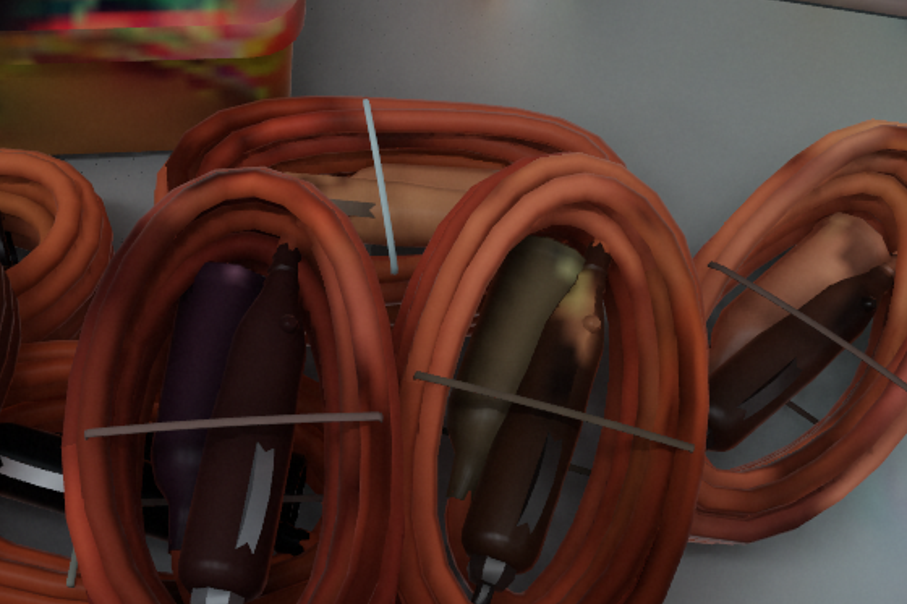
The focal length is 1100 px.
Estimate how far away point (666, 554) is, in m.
0.263
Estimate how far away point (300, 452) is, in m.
0.316
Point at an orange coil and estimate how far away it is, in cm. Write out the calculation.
Pixel: (219, 459)
Edges: (61, 462), (403, 455)
Apparent size = sqrt((403 - 61)**2 + (462 - 455)**2) = 342 px
Actual size ~ 7.6 cm
Depth = focal length * actual size / apparent size = 1100 * 7.6 / 342 = 24.4 cm
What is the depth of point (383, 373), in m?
0.253
